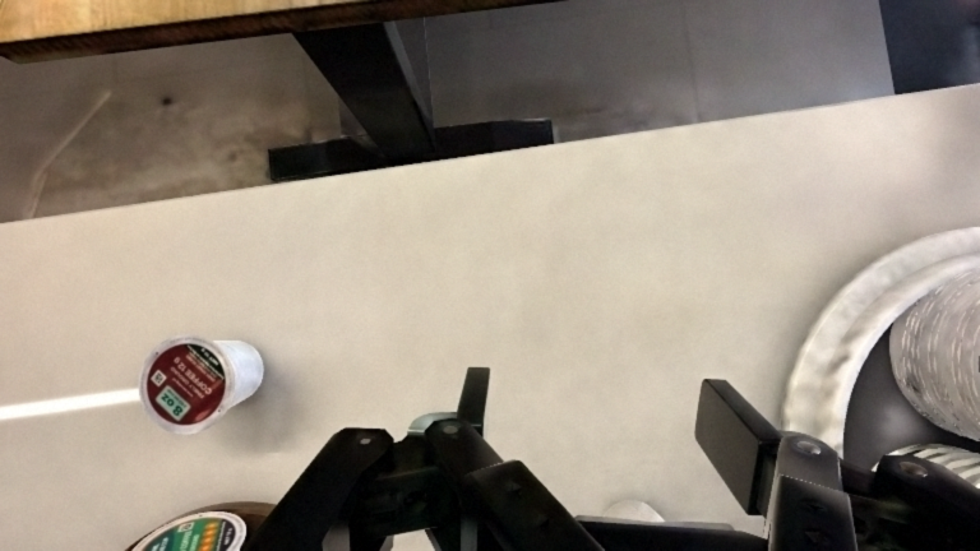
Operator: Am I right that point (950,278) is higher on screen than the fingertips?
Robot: Yes.
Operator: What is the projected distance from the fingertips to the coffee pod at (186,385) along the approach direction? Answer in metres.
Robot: 0.07 m forward.
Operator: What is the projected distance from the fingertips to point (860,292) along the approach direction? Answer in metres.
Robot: 0.12 m forward.
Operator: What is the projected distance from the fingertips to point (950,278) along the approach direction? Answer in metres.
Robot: 0.11 m forward.
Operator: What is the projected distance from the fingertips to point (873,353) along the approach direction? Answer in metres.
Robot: 0.11 m forward.
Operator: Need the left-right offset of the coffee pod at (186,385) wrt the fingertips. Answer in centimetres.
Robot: My estimate is 19 cm left.
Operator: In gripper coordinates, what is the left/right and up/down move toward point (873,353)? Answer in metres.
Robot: Move the gripper 0.18 m right and 0.03 m down.
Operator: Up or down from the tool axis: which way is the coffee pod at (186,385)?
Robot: Shift down.
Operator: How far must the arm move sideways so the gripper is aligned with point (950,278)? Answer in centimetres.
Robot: 21 cm right, more or less.
